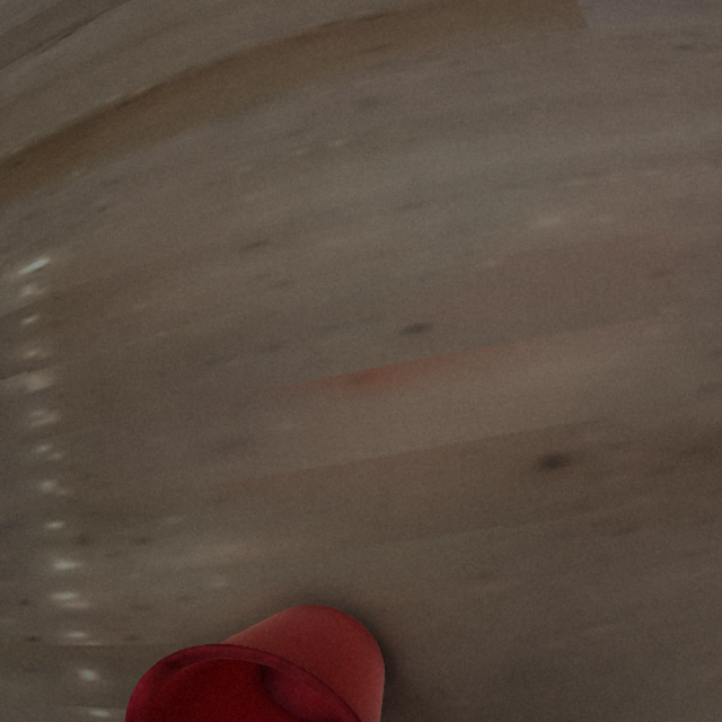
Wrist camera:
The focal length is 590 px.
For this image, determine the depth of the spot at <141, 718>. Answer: ~13.6 centimeters
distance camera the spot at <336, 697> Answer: ~12.5 centimeters
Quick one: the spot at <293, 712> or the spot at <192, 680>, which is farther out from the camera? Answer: the spot at <293, 712>
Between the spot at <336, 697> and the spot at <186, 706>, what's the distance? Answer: ~6.7 centimeters
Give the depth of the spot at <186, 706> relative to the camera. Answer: ~15.9 centimeters
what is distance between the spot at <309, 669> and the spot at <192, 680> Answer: ~5.0 centimeters
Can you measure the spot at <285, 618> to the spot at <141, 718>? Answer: ~6.0 centimeters
